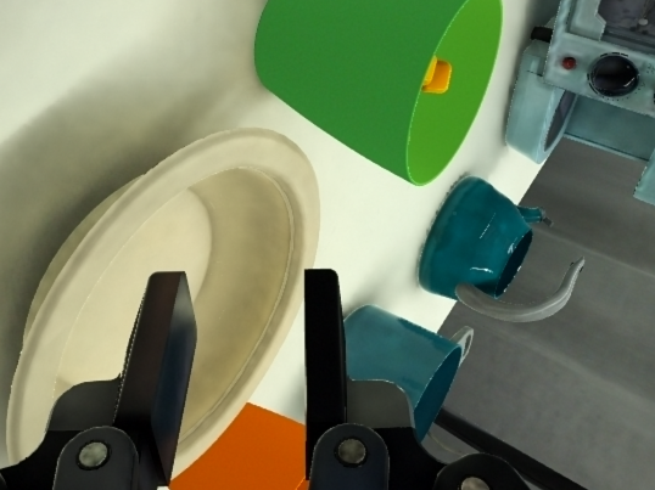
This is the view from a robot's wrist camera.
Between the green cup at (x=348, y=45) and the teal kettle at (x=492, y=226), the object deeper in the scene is the teal kettle.
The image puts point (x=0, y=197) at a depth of 0.19 metres.
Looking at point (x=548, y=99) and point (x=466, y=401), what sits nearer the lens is point (x=548, y=99).
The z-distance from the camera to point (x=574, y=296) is 1.05 metres.
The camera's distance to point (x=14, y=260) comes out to 0.20 metres.
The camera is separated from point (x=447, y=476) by 0.10 metres.
